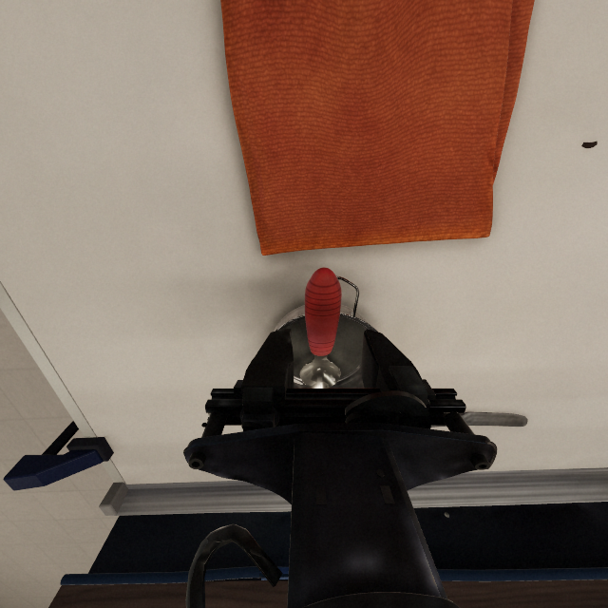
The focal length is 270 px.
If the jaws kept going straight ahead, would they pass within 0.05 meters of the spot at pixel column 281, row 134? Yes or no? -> no
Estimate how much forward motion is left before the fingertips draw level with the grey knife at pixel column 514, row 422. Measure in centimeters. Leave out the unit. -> 7.3
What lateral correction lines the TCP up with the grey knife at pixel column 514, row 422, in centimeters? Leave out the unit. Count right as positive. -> 19.7
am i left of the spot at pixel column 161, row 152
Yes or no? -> no
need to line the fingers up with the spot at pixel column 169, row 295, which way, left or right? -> left
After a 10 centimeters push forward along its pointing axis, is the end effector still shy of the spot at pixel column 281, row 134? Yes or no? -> no
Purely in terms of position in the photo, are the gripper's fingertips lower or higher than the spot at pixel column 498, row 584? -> higher
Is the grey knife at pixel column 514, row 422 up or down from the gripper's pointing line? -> down
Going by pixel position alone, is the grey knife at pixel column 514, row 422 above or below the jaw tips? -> below
